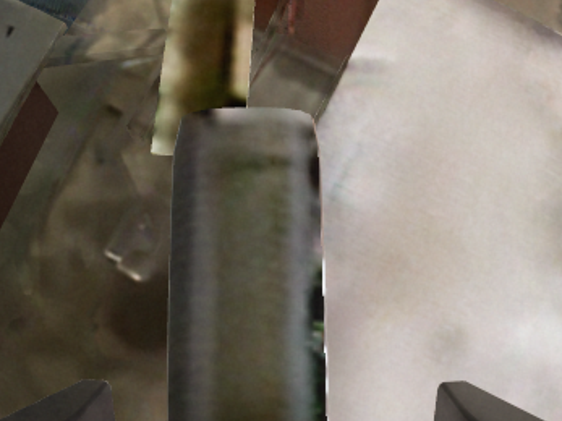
the point at (206, 267) z distance from camera:
12.3 centimetres
the scraper at (256, 344) camera depth:
11.9 centimetres
camera range to the point at (29, 20):
75.3 centimetres
Euclidean distance the scraper at (256, 344) to the point at (94, 413):
4.2 centimetres
farther target (the point at (211, 131), the point at (34, 408)):
The point at (211, 131)
camera-to-point at (245, 342) distance:
11.9 centimetres
line length the point at (206, 267) to the point at (245, 342):
1.6 centimetres
the point at (29, 20)–the point at (34, 408) distance:
78.4 centimetres
